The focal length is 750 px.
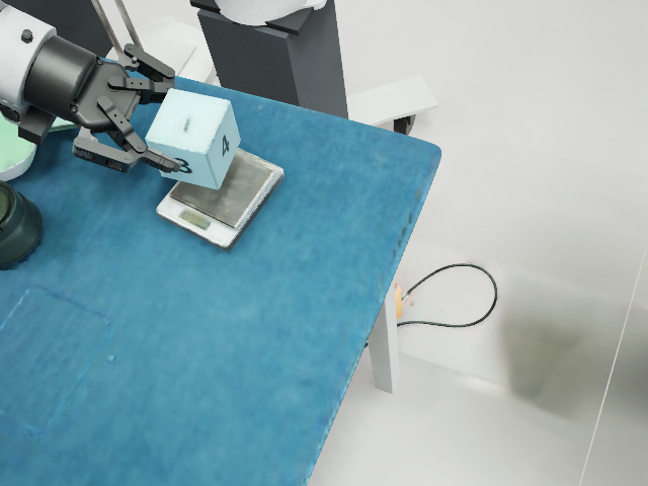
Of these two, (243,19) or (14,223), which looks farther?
(243,19)

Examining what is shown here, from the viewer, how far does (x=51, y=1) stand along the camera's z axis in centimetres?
128.4

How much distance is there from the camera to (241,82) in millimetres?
1140

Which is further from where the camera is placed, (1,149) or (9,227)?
(1,149)

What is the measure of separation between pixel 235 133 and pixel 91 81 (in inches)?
6.13

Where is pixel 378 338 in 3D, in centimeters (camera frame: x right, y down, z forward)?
(9.1, 16.0, 126.3)

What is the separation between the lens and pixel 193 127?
30.12 inches

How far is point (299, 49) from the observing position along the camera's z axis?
105.4 cm

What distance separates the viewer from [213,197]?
34.10 inches

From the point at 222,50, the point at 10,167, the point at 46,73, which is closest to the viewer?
the point at 46,73

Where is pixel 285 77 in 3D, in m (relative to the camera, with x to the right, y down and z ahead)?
(-0.056, -0.237, 1.079)

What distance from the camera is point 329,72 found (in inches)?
46.74

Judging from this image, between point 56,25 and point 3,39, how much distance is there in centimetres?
64.4

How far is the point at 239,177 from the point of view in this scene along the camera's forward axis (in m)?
0.876

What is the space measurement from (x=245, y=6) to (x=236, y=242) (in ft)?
1.135

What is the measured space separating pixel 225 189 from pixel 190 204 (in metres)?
0.043

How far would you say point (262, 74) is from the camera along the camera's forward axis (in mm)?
1097
